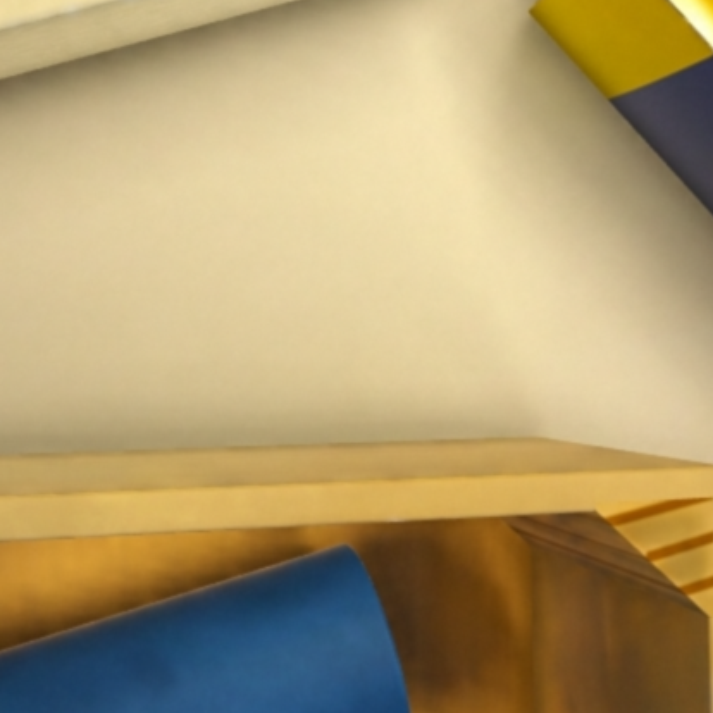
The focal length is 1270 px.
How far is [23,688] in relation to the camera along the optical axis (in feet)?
0.533

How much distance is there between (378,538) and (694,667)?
61mm

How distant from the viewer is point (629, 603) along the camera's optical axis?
0.168m

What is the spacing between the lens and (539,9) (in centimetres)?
20.1

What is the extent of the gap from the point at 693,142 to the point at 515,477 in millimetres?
81

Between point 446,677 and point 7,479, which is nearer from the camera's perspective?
point 7,479

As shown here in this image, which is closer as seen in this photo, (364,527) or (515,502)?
(515,502)

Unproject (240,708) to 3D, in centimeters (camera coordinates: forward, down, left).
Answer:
(16.3, 4.5, 1.5)

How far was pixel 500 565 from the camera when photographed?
20.3 centimetres

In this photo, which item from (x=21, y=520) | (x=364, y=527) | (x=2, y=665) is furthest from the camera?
(x=364, y=527)

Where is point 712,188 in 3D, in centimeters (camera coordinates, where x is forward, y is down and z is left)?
(20.5, -2.8, -5.8)

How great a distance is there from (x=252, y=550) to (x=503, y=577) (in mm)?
41

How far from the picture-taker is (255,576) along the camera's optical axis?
17.7cm

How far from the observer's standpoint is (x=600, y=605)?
177 mm

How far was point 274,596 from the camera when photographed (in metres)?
0.171

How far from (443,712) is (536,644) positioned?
18 mm

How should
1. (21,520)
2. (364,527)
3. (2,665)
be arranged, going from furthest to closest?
(364,527) > (2,665) > (21,520)

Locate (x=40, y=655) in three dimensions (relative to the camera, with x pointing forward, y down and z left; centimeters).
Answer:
(16.7, 3.9, 4.1)

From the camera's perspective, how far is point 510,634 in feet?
0.666

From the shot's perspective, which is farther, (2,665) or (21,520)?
(2,665)

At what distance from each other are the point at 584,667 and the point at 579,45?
9.7 centimetres

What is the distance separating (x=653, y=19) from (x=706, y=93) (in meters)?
0.014

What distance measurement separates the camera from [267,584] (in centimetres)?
17.3
